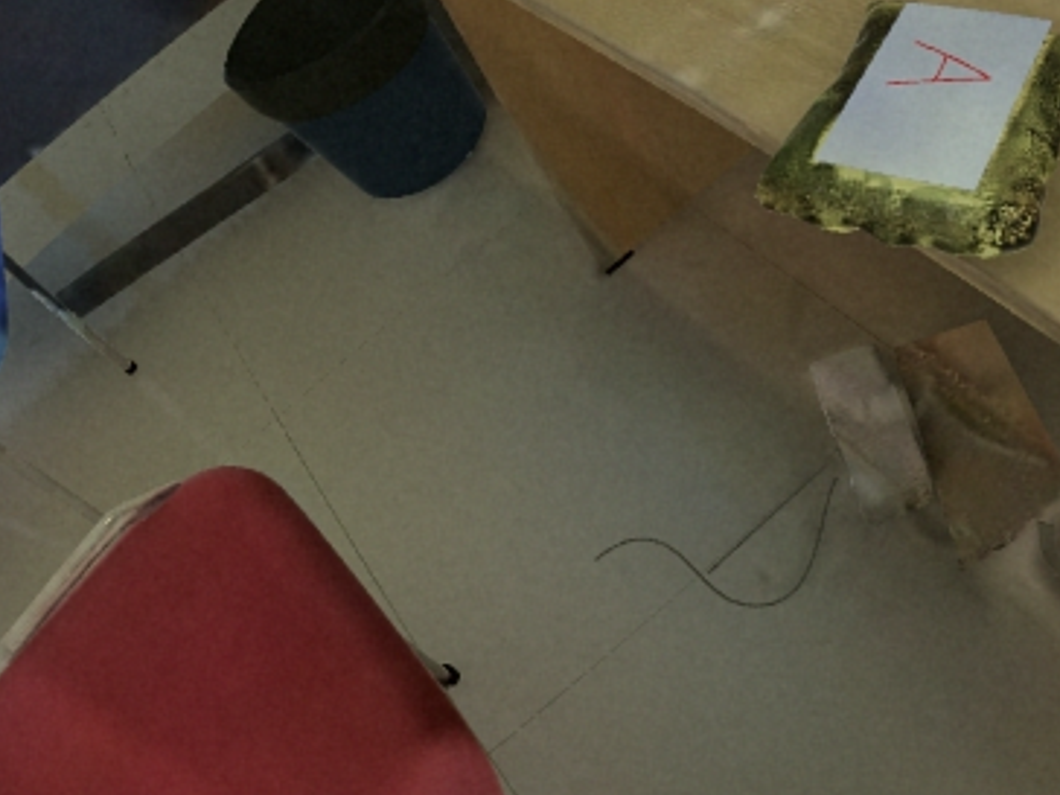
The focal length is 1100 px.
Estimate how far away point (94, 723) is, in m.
0.674
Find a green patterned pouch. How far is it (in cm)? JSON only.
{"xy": [953, 167], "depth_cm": 29.2}
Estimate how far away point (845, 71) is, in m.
0.336
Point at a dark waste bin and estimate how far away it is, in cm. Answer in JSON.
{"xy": [394, 68], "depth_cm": 148.2}
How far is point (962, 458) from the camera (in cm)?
101.4
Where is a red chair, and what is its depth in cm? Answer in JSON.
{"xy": [228, 709], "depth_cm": 64.0}
